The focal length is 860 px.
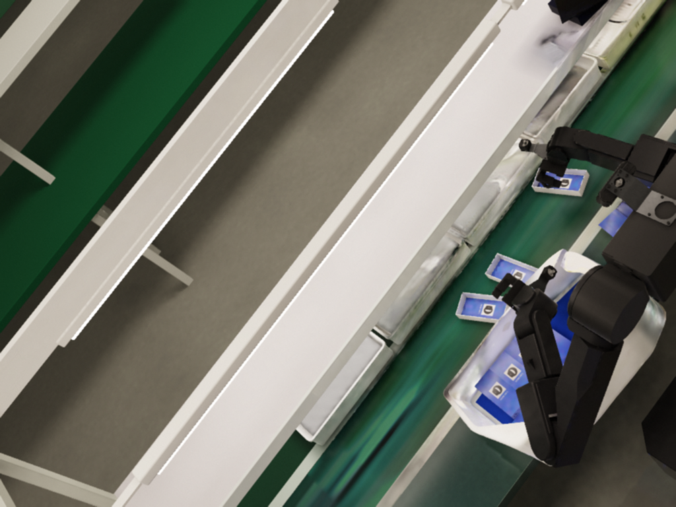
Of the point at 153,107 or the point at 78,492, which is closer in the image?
the point at 78,492

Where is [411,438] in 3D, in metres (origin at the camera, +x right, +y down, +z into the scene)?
(0.197, 0.495, 2.311)

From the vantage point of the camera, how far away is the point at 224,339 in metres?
3.88

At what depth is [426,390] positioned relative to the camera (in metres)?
2.36

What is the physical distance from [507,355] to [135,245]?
98.2cm

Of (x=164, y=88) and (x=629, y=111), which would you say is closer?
(x=629, y=111)

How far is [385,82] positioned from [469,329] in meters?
2.02

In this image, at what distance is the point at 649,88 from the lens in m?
2.43

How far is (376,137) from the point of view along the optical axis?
3.97 meters

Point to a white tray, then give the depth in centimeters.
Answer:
[581, 173], 240.7 centimeters

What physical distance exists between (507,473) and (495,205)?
759 millimetres

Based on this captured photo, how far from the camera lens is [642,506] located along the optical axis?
261.4 centimetres

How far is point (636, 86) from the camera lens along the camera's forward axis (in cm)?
246.0

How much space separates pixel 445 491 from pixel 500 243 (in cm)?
71.1

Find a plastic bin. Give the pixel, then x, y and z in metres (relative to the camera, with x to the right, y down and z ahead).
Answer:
(335, 416), at (-0.006, 0.457, 2.422)

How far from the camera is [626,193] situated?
166.6 cm

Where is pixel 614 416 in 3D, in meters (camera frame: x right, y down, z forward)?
(0.895, 0.526, 2.786)

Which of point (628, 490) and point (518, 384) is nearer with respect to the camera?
point (518, 384)

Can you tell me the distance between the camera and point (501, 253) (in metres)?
2.44
